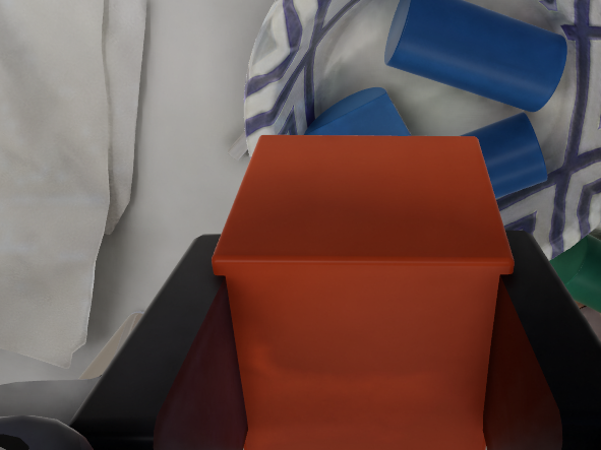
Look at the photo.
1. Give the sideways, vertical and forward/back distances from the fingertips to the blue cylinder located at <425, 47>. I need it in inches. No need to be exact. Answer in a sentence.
In the end effector's own frame, reaching the blue cylinder located at <425, 47> takes a move of 1 inch right, 1 inch up and 6 inches forward.
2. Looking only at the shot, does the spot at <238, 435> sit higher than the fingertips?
No.
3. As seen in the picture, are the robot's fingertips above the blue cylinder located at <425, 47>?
No.
